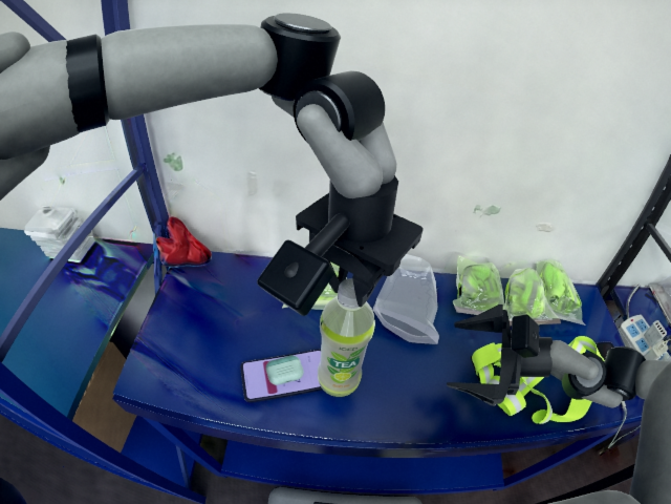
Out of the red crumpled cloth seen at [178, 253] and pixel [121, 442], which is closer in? The red crumpled cloth seen at [178, 253]
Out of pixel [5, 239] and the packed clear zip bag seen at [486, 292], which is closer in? The packed clear zip bag seen at [486, 292]
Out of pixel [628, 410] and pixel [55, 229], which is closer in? Pixel [628, 410]
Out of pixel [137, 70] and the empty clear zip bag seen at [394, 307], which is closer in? Pixel [137, 70]
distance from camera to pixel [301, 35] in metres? 0.208 m
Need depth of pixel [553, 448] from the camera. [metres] 1.084 m
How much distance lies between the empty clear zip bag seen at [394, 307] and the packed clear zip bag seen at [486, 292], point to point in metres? 0.197 m
